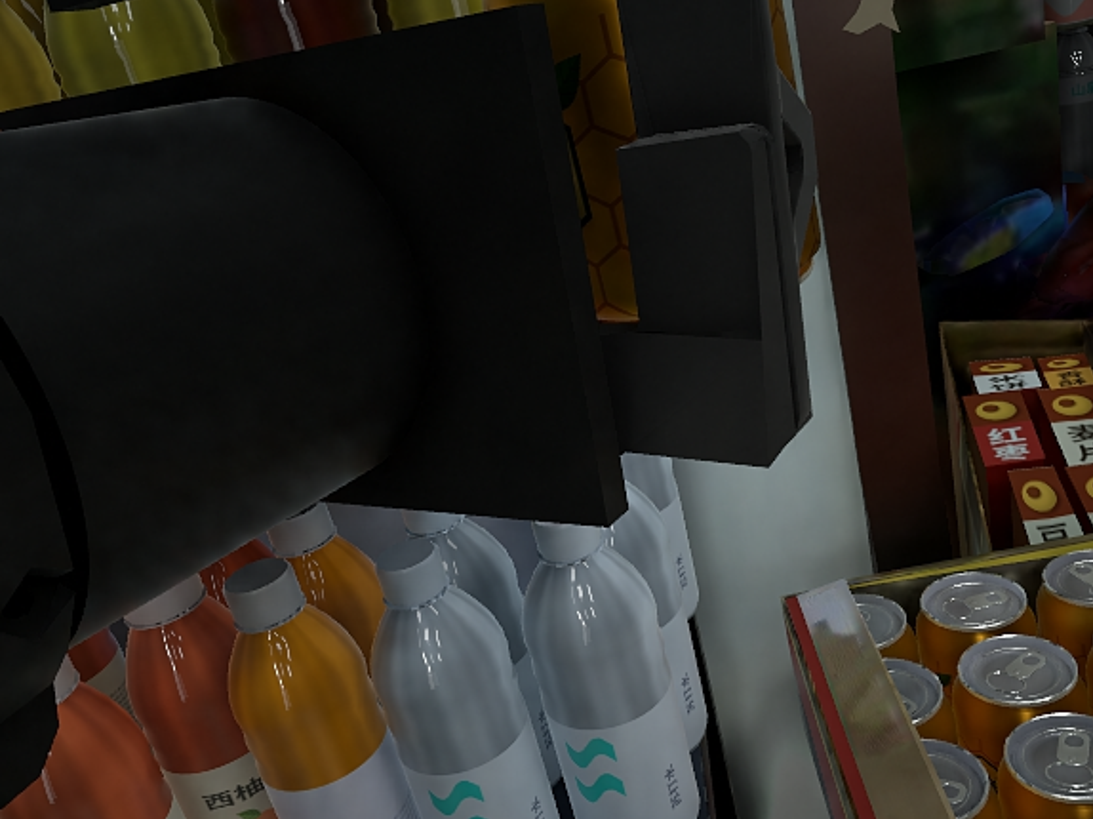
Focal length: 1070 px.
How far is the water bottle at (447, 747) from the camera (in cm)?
50.0
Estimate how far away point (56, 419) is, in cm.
9.8
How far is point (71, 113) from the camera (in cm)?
16.3
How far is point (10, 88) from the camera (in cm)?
40.2
